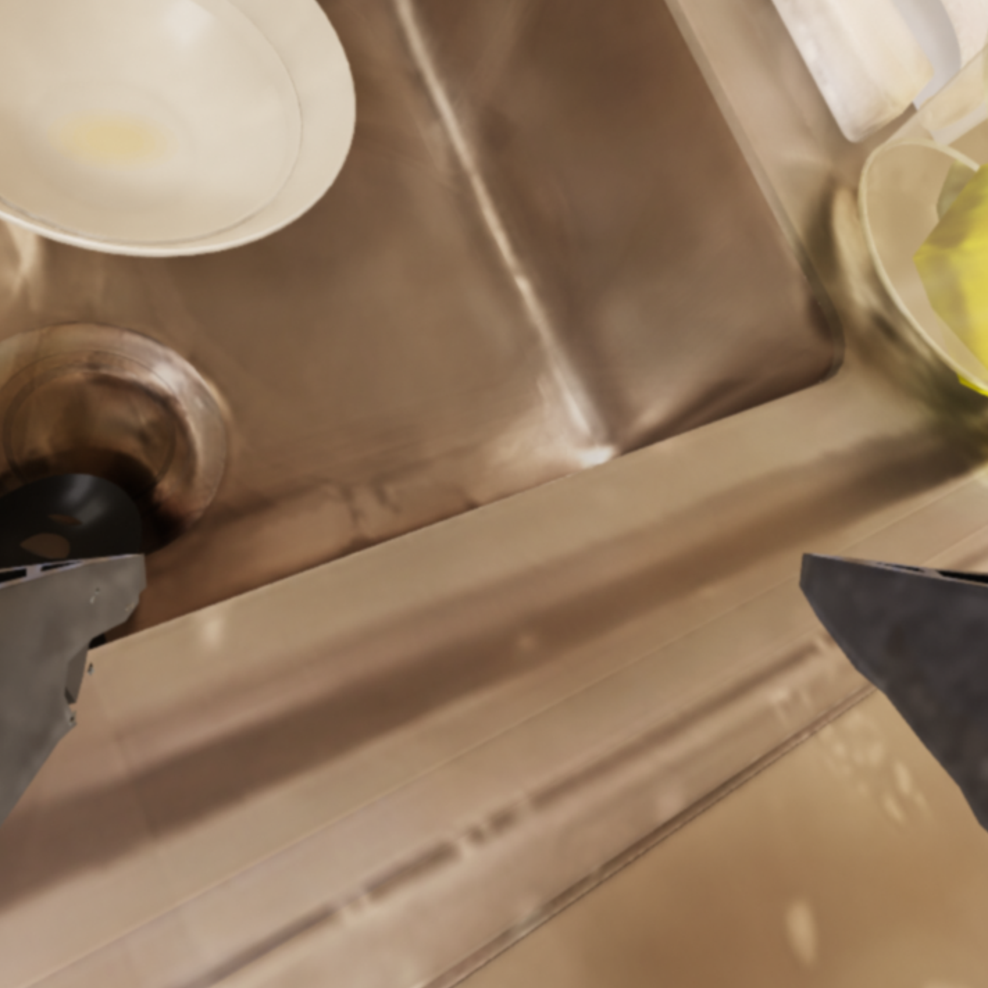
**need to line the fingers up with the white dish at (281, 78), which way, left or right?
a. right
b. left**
b

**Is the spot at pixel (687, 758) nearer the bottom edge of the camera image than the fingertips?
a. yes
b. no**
a

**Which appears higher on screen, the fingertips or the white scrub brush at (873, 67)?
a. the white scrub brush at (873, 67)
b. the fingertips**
a

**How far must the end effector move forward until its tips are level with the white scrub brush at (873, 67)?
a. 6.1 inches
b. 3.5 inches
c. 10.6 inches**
c

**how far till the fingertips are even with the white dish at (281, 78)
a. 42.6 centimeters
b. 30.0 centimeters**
b

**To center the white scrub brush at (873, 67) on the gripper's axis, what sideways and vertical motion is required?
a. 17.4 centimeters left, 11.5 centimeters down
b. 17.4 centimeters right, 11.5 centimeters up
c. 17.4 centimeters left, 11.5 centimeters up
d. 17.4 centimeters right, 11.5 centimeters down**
b

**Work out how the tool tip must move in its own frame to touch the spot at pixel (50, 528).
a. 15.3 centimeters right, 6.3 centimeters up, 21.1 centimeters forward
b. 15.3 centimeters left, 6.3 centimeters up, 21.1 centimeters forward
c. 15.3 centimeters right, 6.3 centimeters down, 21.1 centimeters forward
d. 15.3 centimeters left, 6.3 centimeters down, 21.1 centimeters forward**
d

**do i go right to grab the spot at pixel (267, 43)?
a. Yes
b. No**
b

